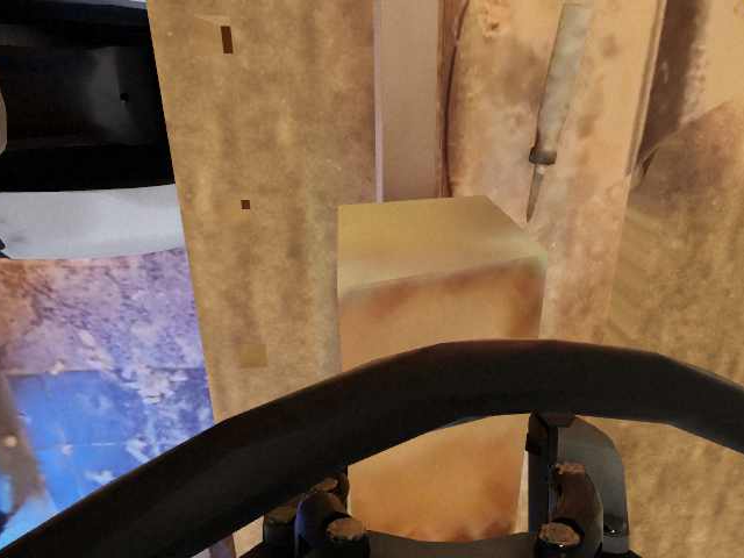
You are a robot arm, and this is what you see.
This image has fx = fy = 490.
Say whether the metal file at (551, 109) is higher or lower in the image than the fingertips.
The metal file at (551, 109) is higher in the image.
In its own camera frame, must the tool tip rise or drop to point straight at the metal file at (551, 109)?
Should be up.
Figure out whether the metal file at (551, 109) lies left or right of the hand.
I'm going with right.
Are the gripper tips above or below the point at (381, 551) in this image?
In the image, the gripper tips are above the point at (381, 551).
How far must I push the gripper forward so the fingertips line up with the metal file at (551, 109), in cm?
Close to 28 centimeters.
